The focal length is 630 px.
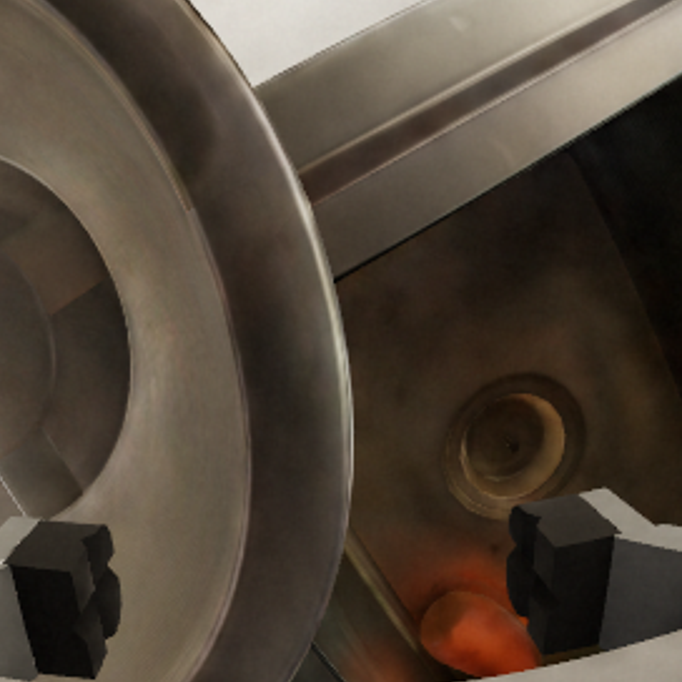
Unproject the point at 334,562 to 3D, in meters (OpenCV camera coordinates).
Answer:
(-0.001, 0.052, 0.141)

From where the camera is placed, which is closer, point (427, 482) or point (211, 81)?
point (211, 81)

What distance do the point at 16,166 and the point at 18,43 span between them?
0.237 ft

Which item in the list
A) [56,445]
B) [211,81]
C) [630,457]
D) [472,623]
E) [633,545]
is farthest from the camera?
[630,457]

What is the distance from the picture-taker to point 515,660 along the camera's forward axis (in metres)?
0.43

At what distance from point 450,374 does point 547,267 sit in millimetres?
104

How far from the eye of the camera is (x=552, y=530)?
7.8 centimetres

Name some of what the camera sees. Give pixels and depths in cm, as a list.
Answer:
- sink drain (500, 465): 49.0 cm

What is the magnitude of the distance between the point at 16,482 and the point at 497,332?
0.33m

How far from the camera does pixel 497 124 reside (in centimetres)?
23.6

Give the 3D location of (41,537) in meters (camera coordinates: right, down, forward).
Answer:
(-0.040, 0.028, 0.077)

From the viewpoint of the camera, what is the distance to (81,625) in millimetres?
73

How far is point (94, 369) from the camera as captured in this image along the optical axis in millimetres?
228

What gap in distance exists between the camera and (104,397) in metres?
0.23

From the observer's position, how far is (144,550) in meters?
0.21

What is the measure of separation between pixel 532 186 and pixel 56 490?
35.6 centimetres

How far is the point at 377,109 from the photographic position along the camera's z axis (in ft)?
0.73

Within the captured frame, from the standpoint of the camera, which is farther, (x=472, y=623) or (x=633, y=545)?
(x=472, y=623)
